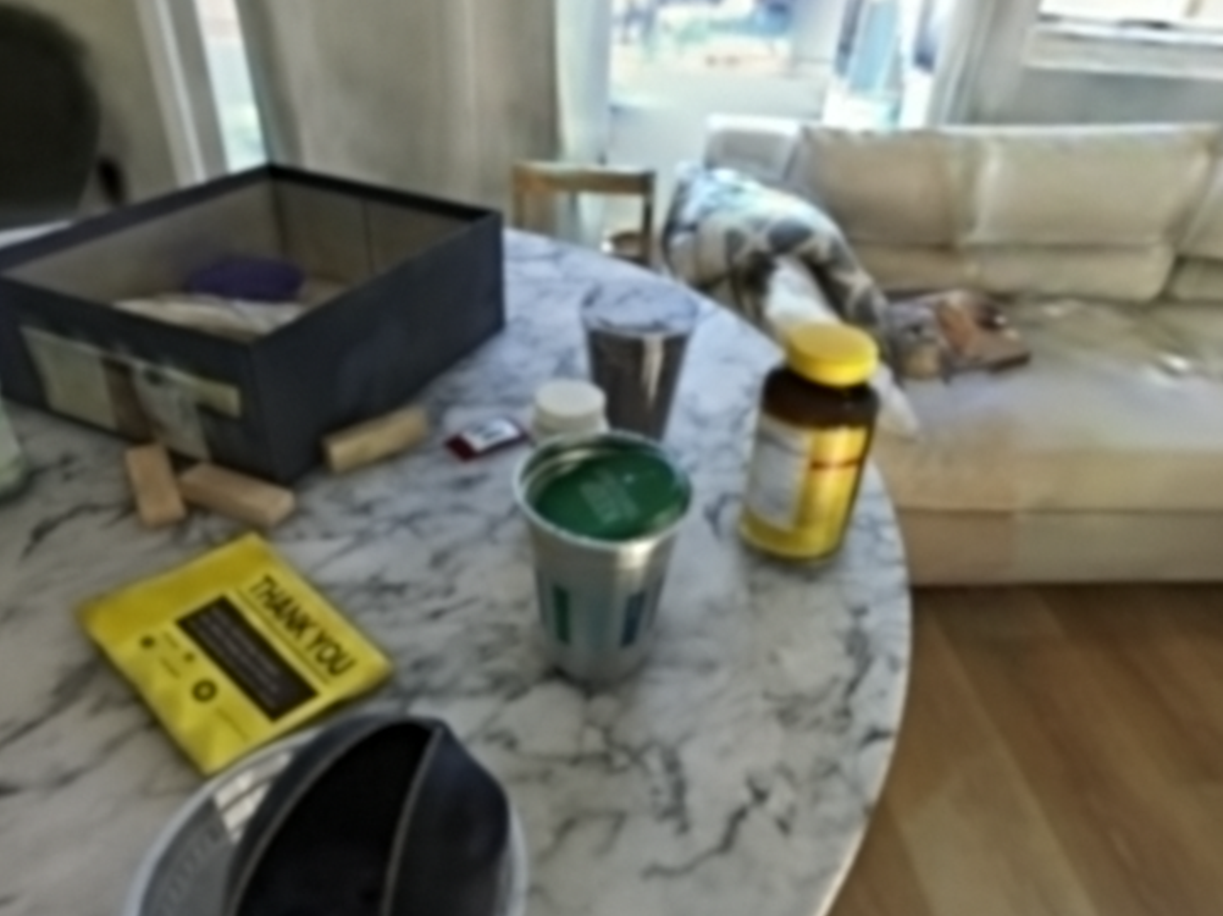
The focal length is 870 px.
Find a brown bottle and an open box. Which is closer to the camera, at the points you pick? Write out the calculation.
Brown bottle: pixel (812, 469), depth ≈ 54.4 cm
Open box: pixel (402, 288), depth ≈ 66.6 cm
Depths: 54.4 < 66.6
Answer: brown bottle
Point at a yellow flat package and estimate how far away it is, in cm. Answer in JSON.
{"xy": [210, 669], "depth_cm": 46.3}
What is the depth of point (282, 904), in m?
0.319
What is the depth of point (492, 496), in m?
0.629
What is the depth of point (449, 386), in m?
0.746
